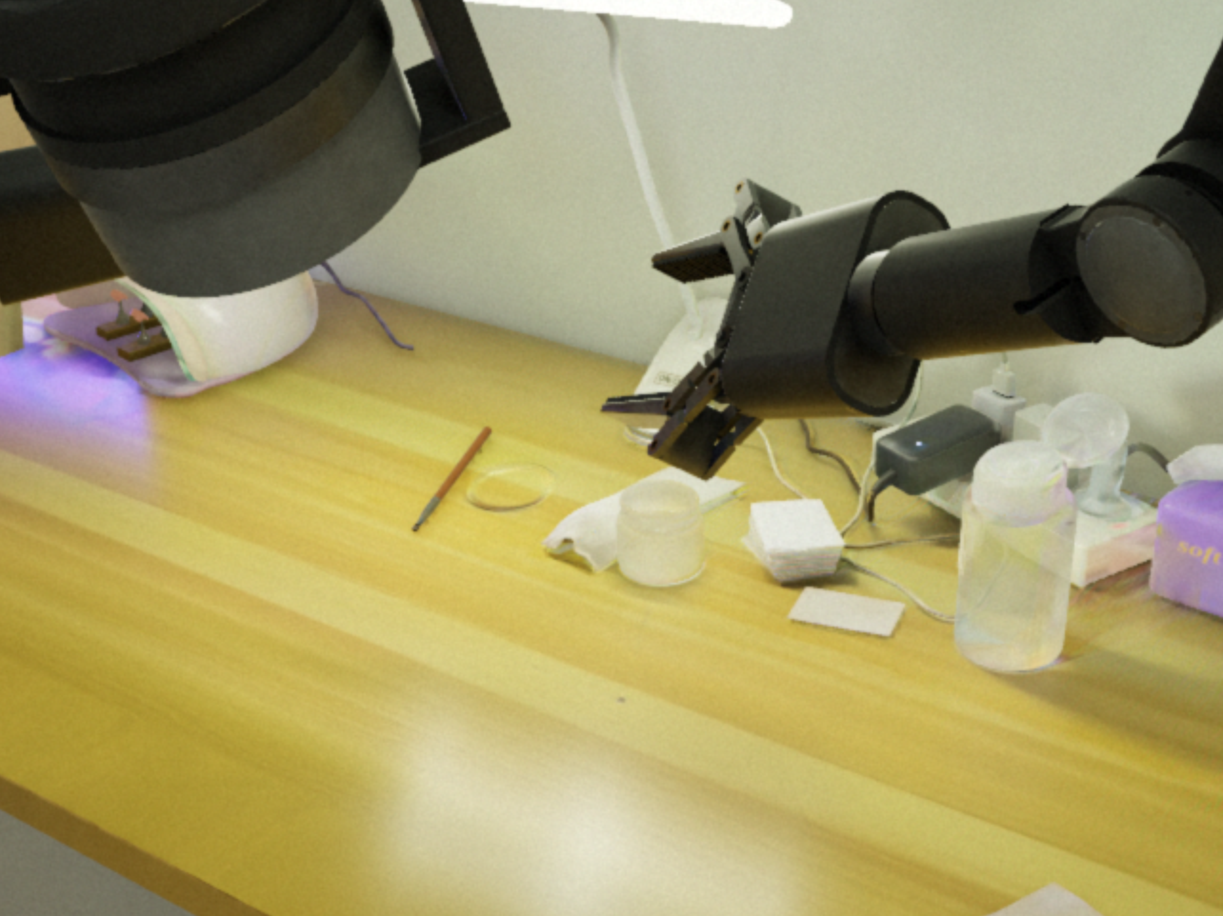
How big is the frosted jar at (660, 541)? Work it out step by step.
Actual size ≈ 6.6 cm
Endpoints: (660, 479), (660, 584)
Size in the image = 584 - 479 = 105 px
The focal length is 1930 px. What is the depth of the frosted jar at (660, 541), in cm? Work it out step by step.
Distance from the camera = focal length · actual size / size in the image = 1930 · 6.6 / 105 = 121.3 cm
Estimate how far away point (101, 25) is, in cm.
43.4
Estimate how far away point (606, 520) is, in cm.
117.5
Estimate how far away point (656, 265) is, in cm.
93.6
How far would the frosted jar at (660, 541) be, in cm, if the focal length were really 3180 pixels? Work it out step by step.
Distance from the camera = focal length · actual size / size in the image = 3180 · 6.6 / 105 = 199.9 cm
